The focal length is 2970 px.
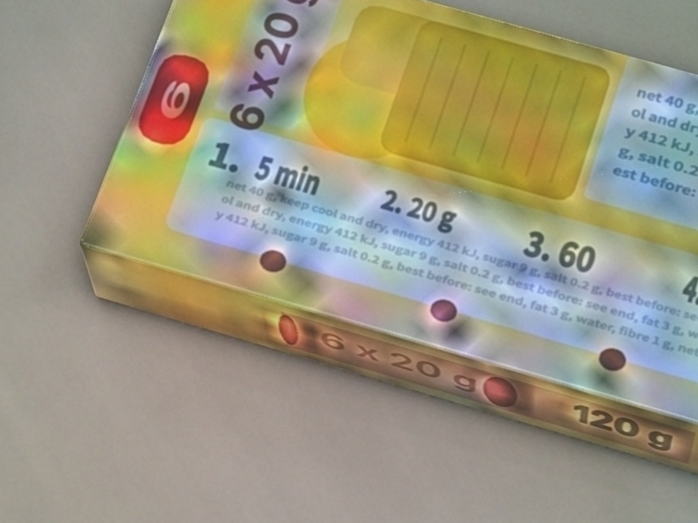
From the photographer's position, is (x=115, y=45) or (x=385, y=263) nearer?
(x=385, y=263)

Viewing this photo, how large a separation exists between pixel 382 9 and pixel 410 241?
0.051 m

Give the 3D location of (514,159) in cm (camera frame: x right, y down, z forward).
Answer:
(3.3, -2.0, 58.9)

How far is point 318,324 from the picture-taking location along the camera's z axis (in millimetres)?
583

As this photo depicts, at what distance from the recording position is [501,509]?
1.942 ft

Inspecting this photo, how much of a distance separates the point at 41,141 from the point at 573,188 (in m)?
0.117

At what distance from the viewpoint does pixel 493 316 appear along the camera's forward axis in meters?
0.576

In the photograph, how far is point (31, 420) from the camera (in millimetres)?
602

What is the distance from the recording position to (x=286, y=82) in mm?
597

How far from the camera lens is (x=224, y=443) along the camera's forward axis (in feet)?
1.965

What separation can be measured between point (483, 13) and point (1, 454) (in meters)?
0.139

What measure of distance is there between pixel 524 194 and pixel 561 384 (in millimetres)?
40

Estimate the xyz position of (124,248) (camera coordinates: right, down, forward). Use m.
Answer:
(-0.044, -0.002, 0.584)

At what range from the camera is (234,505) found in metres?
0.594

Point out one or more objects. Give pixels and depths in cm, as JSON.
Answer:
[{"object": "yellow box", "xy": [531, 204], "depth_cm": 58.5}]

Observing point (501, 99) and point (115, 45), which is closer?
point (501, 99)

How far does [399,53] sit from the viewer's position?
599mm
